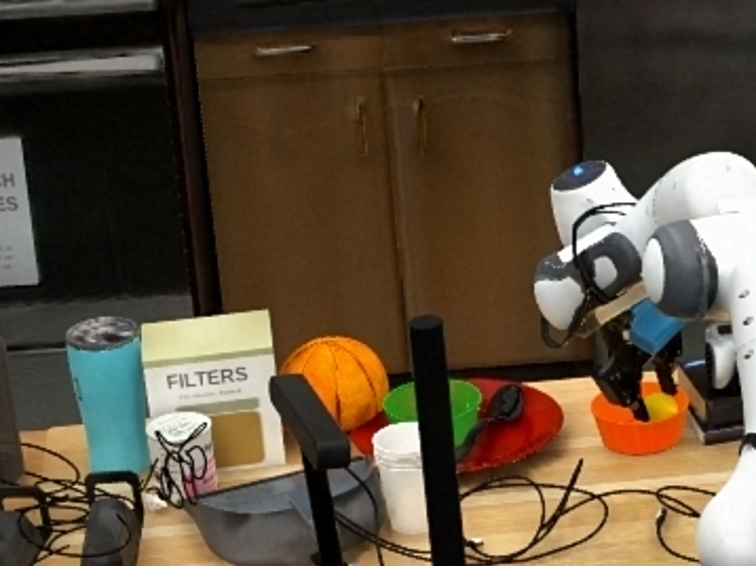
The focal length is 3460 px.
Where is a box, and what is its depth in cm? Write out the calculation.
Position in the image: (220, 385)
Edge pixels: (203, 317), (221, 473)
Size in pixels = sqrt((221 - 203)**2 + (473 - 317)**2) = 157 px
Physical size ~ 19.1 cm
Depth = focal length * physical size / size in pixels = 3460 * 19.1 / 157 = 420.9 cm
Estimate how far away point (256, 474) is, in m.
4.186
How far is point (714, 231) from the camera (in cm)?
355.0
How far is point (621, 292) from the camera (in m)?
3.809
